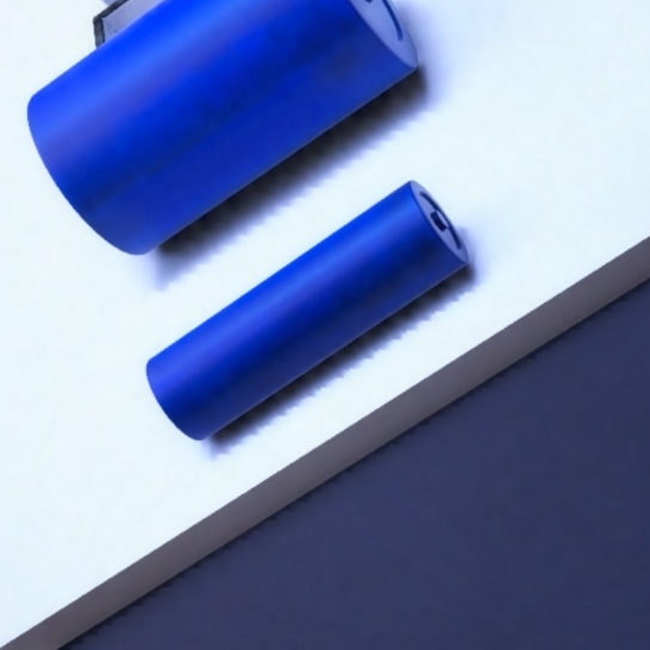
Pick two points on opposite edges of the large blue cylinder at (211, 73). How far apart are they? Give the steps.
Actual size ≈ 3.3 cm
Edges: (160, 2), (276, 164)
Size in the image = sqrt((276 - 160)^2 + (164 - 2)^2) = 199 px
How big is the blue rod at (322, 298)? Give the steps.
Actual size ≈ 5.1 cm
Edges: (160, 408), (447, 216)
Size in the image = sqrt((447 - 160)^2 + (408 - 216)^2) = 345 px
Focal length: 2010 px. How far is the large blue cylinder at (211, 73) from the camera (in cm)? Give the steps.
Depth = focal length * actual size / size in the image = 2010 * 3.3 / 199 = 33.3 cm
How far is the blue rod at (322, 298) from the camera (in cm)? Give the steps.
Depth = focal length * actual size / size in the image = 2010 * 5.1 / 345 = 29.7 cm
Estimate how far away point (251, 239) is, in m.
0.335
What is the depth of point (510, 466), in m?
0.273
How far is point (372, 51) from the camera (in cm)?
31.9
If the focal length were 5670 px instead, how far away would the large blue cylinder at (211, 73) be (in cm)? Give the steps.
Depth = focal length * actual size / size in the image = 5670 * 3.3 / 199 = 94.0 cm
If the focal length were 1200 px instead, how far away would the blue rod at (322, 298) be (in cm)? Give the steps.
Depth = focal length * actual size / size in the image = 1200 * 5.1 / 345 = 17.7 cm
